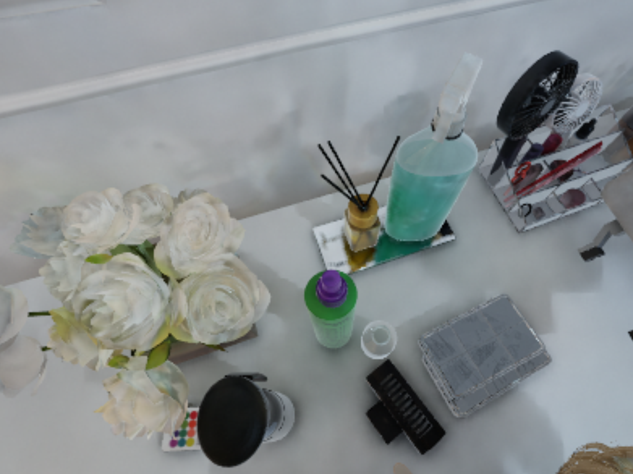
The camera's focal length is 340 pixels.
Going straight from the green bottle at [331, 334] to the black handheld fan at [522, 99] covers 322 millimeters.
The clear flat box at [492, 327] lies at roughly 378 millimeters from the camera.
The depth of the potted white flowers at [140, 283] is 285 millimeters.
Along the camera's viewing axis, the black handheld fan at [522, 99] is 353 millimeters out.
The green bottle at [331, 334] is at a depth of 338 millimeters.
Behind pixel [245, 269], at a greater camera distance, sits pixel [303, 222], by 195 millimeters.
